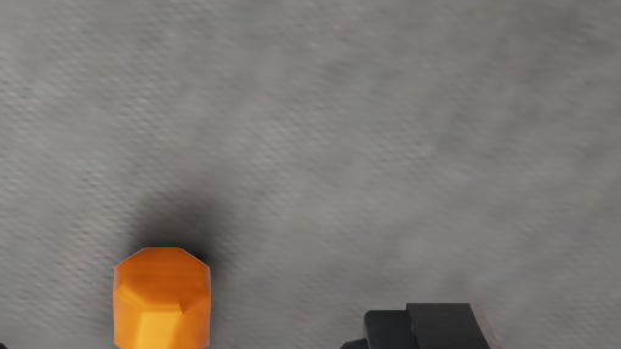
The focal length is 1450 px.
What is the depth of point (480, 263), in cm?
17.1
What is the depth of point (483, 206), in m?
0.166
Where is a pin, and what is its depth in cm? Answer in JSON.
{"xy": [161, 299], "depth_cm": 16.1}
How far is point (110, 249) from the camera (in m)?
0.170
